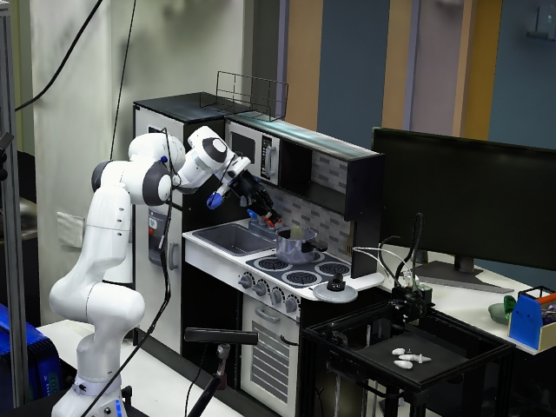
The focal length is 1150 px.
Identify whichever of the grey pot located at (297,243) and the spot at pixel (56,287) lies farther from the camera.

the grey pot located at (297,243)

Who's farther from the camera here, the spot at pixel (334,186) or the spot at pixel (113,248)?

the spot at pixel (334,186)

How far back from the lens is the spot at pixel (391,332)?

11 feet

Calculate the distance from the spot at pixel (56,287) to the spot at pixel (334,186).

3 feet

From this vantage point, how far off is the spot at pixel (298,364)?

11 feet

